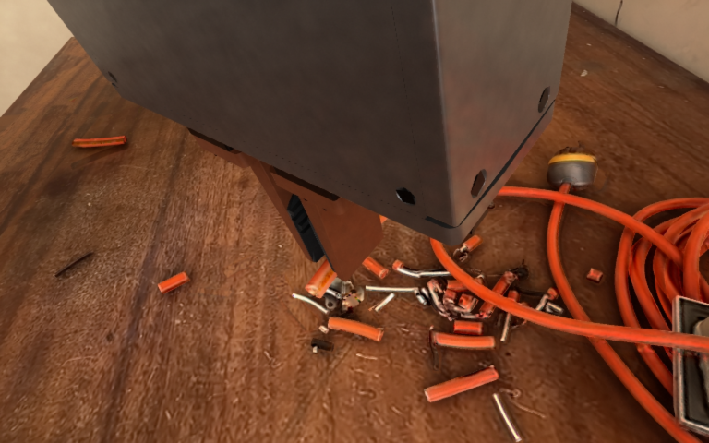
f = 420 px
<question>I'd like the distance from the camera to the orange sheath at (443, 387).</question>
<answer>About 0.24 m.</answer>
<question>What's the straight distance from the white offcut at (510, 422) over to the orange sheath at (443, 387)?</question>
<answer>About 0.04 m.</answer>
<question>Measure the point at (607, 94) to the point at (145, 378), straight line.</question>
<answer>About 0.52 m.</answer>
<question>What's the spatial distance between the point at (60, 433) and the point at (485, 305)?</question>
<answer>About 0.26 m.</answer>
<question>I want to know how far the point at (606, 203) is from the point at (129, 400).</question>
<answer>About 0.37 m.</answer>
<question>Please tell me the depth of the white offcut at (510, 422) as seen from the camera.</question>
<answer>About 0.22 m.</answer>
